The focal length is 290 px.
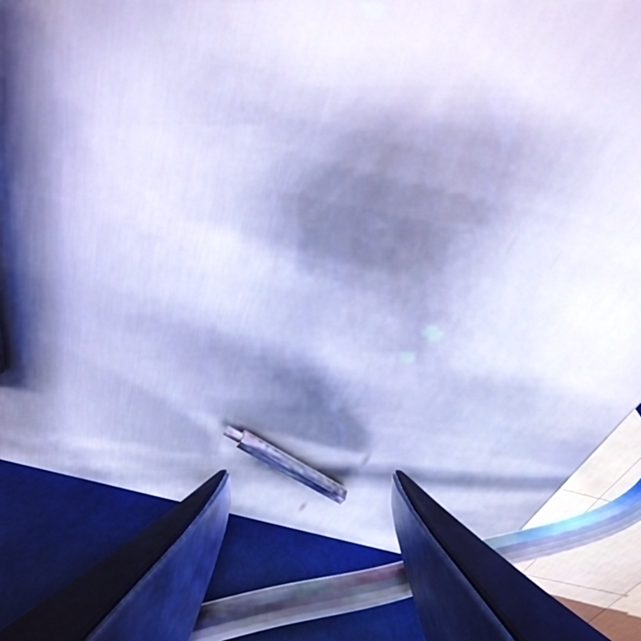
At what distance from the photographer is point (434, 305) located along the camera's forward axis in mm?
78

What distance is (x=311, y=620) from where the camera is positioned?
0.089 m

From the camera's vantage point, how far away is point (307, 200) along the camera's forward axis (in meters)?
0.068

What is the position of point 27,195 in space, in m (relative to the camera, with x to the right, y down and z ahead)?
(-0.069, -0.029, 0.067)

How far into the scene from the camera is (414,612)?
0.331 feet

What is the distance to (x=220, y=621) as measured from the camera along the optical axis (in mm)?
66

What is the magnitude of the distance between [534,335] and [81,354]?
13.0cm

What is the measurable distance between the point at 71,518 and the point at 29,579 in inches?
0.62

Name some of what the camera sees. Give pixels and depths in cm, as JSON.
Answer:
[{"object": "metal spacer", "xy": [302, 476], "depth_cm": 9.4}]

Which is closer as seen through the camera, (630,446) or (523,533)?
(523,533)

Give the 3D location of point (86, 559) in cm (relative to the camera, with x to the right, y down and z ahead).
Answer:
(-6.8, 7.0, 8.4)

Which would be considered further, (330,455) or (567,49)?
(330,455)

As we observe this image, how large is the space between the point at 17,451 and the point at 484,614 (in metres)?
0.137

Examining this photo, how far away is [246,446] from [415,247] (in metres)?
0.076

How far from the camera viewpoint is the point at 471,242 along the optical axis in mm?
72

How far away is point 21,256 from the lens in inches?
2.86

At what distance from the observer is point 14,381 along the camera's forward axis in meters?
0.086
